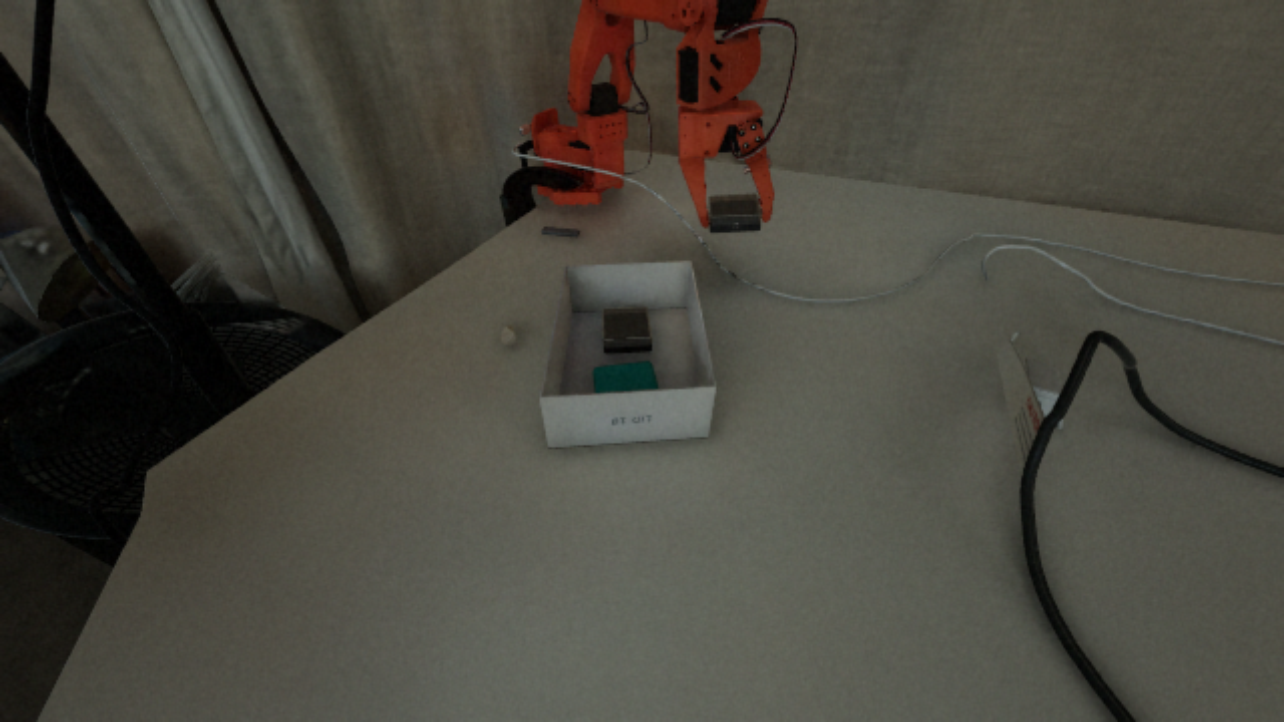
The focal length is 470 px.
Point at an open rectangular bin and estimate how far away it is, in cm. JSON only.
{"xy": [679, 325], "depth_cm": 43.2}
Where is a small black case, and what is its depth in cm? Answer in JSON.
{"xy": [626, 321], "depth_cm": 41.0}
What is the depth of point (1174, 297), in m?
0.466
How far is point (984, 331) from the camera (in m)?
0.428
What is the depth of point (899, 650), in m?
0.239
